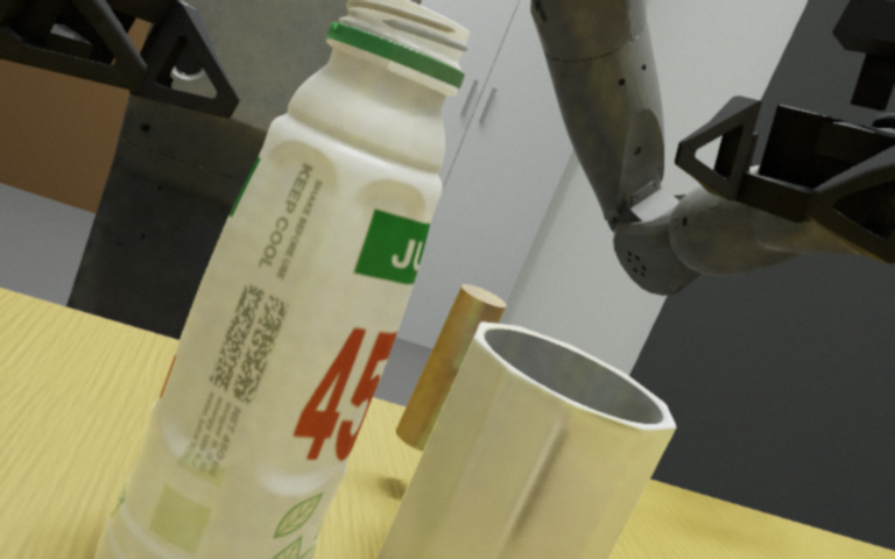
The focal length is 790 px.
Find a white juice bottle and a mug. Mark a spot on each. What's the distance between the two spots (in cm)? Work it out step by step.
White juice bottle: at (246, 354), depth ≈ 21.5 cm
Mug: at (514, 443), depth ≈ 27.1 cm
Difference in the image plane ≈ 8.5 cm
Depth difference = 27.1 - 21.5 = 5.6 cm
Total distance = √(difference in the image plane² + depth difference²) = √(8.5² + 5.6²) = 10.2 cm
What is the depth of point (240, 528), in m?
0.225
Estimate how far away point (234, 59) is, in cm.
60.6
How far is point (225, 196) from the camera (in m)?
0.687
